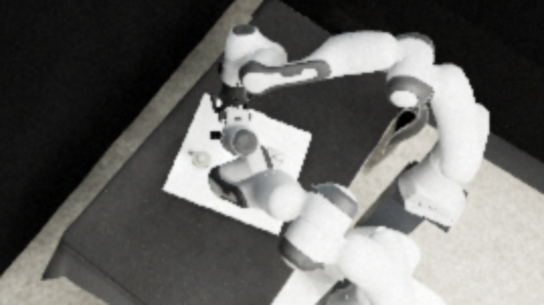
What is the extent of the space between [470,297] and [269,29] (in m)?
1.466

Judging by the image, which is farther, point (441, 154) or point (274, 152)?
point (274, 152)

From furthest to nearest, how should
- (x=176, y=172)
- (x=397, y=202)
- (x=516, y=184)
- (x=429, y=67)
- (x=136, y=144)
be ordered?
1. (x=516, y=184)
2. (x=136, y=144)
3. (x=397, y=202)
4. (x=176, y=172)
5. (x=429, y=67)

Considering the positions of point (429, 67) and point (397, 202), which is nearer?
point (429, 67)

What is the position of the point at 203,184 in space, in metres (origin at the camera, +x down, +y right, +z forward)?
(0.102, -0.216, 2.294)

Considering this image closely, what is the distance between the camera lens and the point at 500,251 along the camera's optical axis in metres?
3.342

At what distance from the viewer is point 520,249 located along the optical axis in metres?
3.369

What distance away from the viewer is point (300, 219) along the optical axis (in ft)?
5.535

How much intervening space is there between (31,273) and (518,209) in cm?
217.1

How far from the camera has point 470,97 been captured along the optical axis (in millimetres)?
1994

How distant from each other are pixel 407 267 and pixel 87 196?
1584 mm

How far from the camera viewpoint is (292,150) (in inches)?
95.29

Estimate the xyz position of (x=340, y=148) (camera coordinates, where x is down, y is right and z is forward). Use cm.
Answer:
(-1.4, 22.6, 247.2)

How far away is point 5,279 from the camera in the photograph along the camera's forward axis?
2.796 m

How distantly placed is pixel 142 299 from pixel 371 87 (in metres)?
1.101

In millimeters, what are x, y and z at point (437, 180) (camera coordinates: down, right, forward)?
(85, 499, 2287)

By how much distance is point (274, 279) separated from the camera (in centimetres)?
221.2

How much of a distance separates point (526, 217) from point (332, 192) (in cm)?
205.1

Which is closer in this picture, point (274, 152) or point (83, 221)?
point (83, 221)

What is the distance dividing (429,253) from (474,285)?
22.3 centimetres

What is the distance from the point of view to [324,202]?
1673mm

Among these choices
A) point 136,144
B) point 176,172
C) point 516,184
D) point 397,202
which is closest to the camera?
point 176,172

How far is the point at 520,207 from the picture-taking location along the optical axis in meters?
3.470
